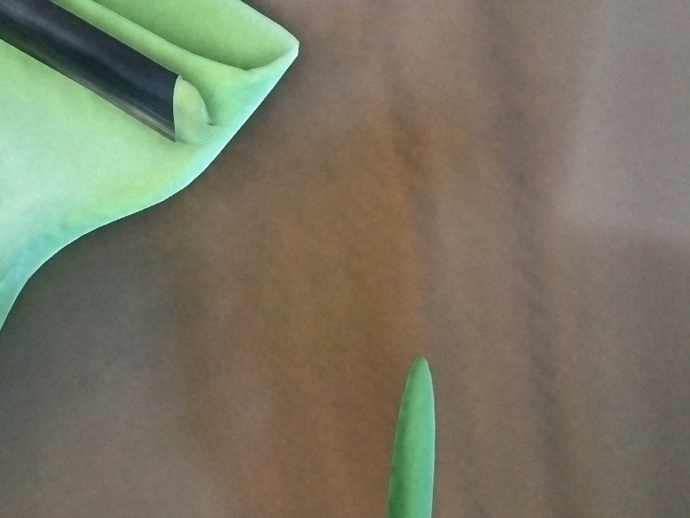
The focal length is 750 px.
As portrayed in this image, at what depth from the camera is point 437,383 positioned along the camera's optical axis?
0.157 meters

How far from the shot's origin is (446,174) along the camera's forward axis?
5.66 inches

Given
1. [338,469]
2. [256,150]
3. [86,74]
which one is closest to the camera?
[86,74]

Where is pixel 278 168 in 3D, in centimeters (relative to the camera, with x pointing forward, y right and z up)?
(14.0, -1.2, 1.7)

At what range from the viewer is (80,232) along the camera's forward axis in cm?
11.5

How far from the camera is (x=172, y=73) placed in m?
0.105

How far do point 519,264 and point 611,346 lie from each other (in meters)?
0.028

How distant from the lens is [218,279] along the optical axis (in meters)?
0.145

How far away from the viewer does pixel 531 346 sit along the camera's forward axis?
0.515ft

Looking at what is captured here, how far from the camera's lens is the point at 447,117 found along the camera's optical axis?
0.140m

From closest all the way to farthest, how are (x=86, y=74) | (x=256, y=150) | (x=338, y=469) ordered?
1. (x=86, y=74)
2. (x=256, y=150)
3. (x=338, y=469)

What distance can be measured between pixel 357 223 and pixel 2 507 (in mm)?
95

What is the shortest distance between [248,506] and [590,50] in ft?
0.379

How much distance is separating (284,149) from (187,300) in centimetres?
3.5

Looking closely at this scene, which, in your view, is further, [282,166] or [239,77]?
[282,166]

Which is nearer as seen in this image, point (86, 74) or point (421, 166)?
point (86, 74)

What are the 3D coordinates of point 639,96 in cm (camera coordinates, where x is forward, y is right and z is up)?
(14.3, 5.6, 3.1)

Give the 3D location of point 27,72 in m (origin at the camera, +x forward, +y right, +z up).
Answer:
(0.109, -0.046, 0.027)

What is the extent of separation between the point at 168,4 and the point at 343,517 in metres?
0.111

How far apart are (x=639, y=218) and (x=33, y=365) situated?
4.87 inches

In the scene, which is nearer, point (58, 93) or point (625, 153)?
point (58, 93)

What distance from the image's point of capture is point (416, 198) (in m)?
0.145

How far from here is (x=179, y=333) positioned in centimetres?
14.8
